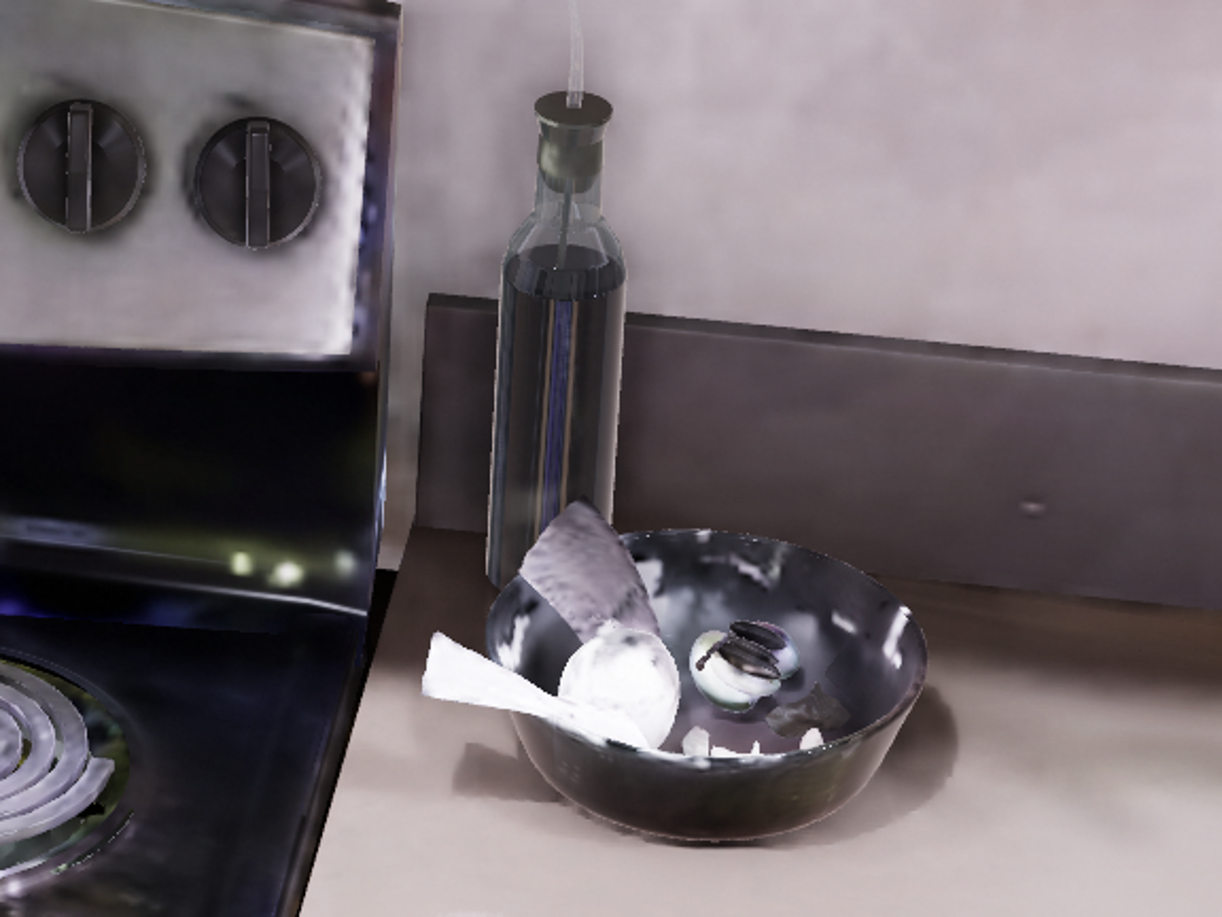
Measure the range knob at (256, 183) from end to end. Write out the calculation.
True span ≈ 5.4 cm
Endpoints: (256, 117), (256, 248)
Span in pixels = 248 − 117 = 131 px
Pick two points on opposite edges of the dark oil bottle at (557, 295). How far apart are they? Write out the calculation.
True span ≈ 5.1 cm
Endpoints: (500, 292), (625, 300)
Span in pixels = √((625 − 500)² + (300 − 292)²) = 125 px
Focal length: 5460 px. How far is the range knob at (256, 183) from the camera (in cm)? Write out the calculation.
Distance from the camera = focal length × true span ÷ span in pixels = 5460 × 5.4 ÷ 131 = 225.1 cm
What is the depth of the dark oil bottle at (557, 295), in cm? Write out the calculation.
Distance from the camera = focal length × true span ÷ span in pixels = 5460 × 5.1 ÷ 125 = 222.8 cm
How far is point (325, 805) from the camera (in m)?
2.192
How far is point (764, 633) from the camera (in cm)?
219.7
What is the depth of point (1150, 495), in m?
2.289
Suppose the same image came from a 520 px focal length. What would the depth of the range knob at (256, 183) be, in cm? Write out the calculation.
Distance from the camera = focal length × true span ÷ span in pixels = 520 × 5.4 ÷ 131 = 21.4 cm
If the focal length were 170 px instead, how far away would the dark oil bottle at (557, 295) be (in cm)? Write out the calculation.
Distance from the camera = focal length × true span ÷ span in pixels = 170 × 5.1 ÷ 125 = 6.9 cm
